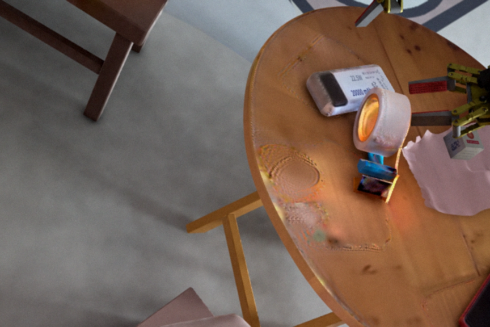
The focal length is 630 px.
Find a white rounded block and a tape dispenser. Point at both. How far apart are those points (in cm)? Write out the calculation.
White rounded block: at (347, 84), depth ≈ 97.9 cm
Tape dispenser: at (373, 122), depth ≈ 96.7 cm
Difference in the image plane ≈ 7.1 cm
Depth difference = 97.9 - 96.7 = 1.2 cm
Distance = √(difference in the image plane² + depth difference²) = √(7.1² + 1.2²) = 7.2 cm
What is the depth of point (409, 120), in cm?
89.9
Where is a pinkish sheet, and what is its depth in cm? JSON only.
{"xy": [436, 172], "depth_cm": 101.5}
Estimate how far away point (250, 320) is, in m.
1.255
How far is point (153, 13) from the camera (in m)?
1.186
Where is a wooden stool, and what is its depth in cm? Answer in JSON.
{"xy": [145, 13], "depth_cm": 117.5}
